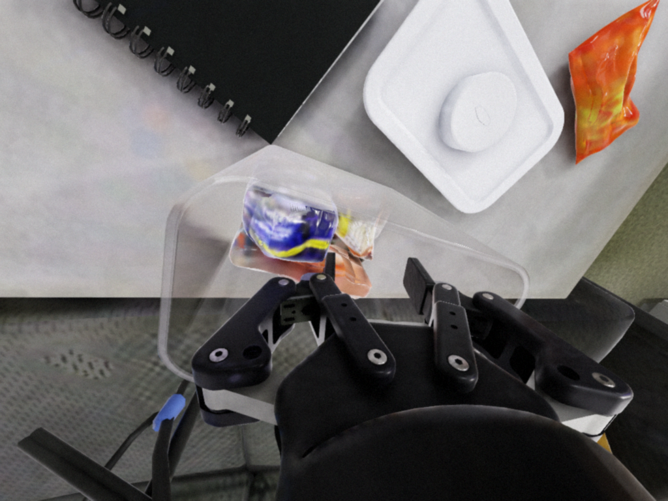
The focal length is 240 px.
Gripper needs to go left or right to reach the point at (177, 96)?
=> Pretty sure it's left.
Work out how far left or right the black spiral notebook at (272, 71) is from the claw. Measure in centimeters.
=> Maybe 6.8 cm to the left.
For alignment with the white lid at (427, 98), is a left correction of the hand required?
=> No
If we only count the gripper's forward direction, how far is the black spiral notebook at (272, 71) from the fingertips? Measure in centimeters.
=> That'd be 4.3 cm.
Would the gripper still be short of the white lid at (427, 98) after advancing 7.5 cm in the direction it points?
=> No
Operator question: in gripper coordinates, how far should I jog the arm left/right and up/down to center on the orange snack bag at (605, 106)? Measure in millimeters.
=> It's 200 mm to the right and 109 mm up.
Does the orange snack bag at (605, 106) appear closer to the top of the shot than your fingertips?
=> Yes.
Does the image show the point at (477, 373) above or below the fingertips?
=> In the image, the point at (477, 373) is below the fingertips.
